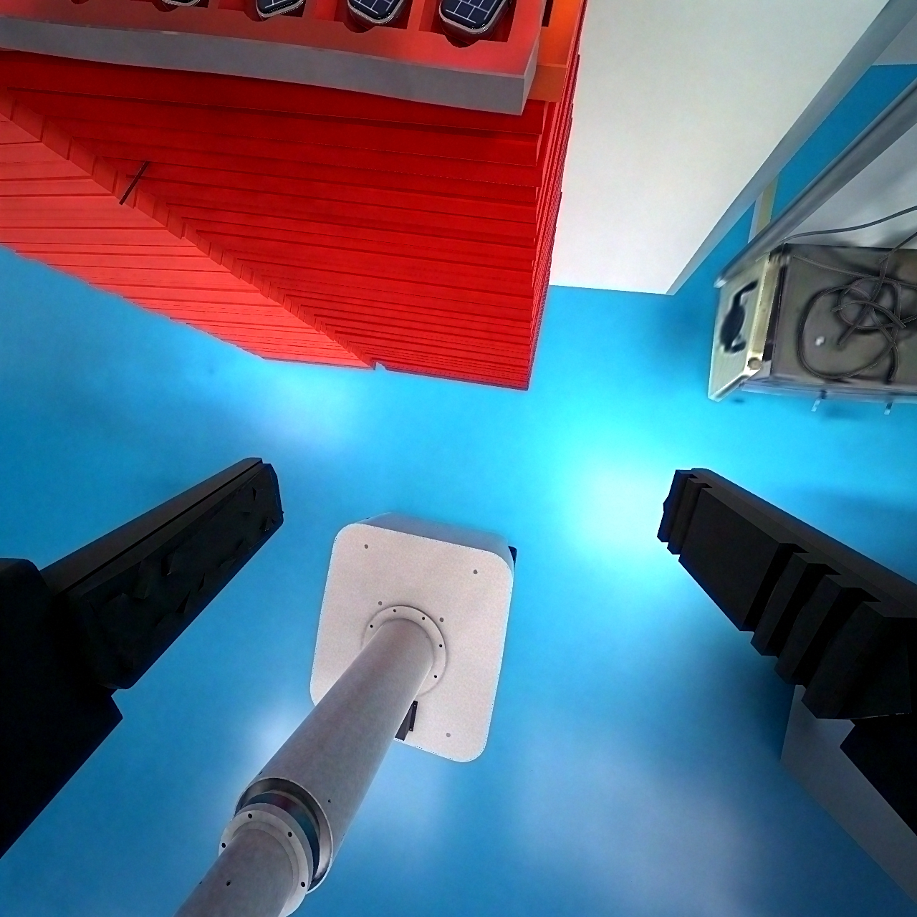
Query: What's the remaining forward stroke to the surface at x=496, y=24? Round it. Reply in plain English.
Result: 26cm forward.
Query: How would the gripper need to translate, in its own coordinates, for its tips to touch the surface at x=524, y=211? Round it. Reply in plain English.
Result: Shift 6cm to the right, 15cm up and 38cm forward.
Query: fingers -> the surface at x=344, y=16: lateral, vertical, depth? Round it. Reply in plain English.
Result: The fingertips need to go 10cm to the left, 25cm up and 29cm forward.
Query: the move, not forward, that aims the claw at the surface at x=496, y=24? Round it. Reply in plain English.
Result: Adjust 2cm to the right and 23cm up.
